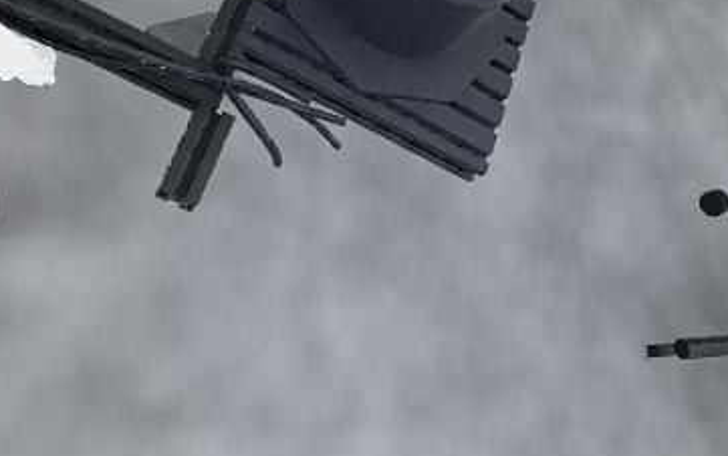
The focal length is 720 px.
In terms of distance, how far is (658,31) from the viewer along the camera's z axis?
1638mm

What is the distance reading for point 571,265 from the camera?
1403mm

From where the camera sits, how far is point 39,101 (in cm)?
105.0

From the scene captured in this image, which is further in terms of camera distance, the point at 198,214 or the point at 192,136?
the point at 198,214

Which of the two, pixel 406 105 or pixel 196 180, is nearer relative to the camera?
pixel 196 180

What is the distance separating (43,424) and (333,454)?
17.08 inches

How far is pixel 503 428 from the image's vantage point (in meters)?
1.267

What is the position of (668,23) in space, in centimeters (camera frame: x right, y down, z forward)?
(68.9, -46.4, 165.7)

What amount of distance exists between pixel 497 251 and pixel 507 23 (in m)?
0.919

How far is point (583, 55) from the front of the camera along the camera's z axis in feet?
5.015

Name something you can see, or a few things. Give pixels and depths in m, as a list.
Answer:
- black cables (238, 83): 0.322 m

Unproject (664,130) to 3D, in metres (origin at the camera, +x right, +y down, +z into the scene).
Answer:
(0.649, -0.212, 1.582)

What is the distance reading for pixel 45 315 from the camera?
3.266 feet

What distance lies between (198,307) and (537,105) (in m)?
0.788

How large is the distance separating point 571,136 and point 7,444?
1.145m

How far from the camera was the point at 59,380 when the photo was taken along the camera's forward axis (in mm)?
987

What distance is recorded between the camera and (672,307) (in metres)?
1.488

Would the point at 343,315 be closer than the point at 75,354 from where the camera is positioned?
No
